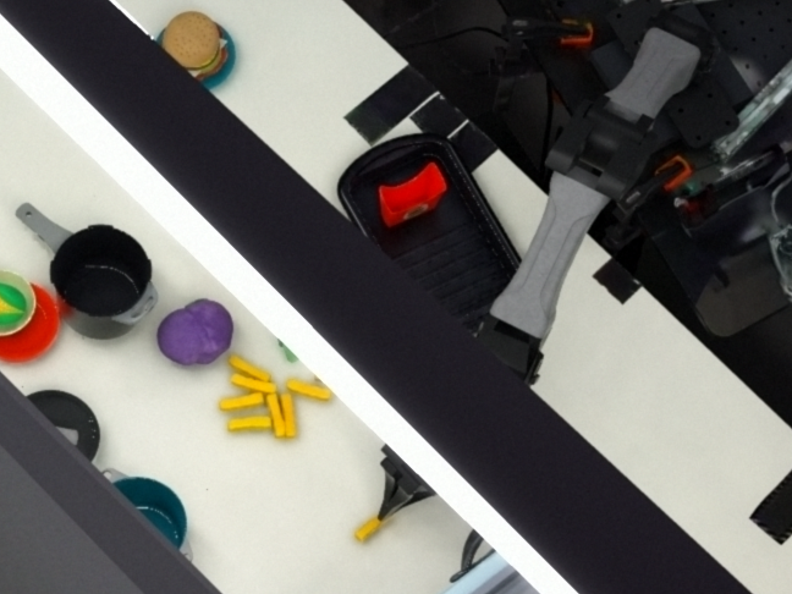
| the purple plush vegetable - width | 0.3 ft. |
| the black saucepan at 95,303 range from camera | 14.8 ft. |
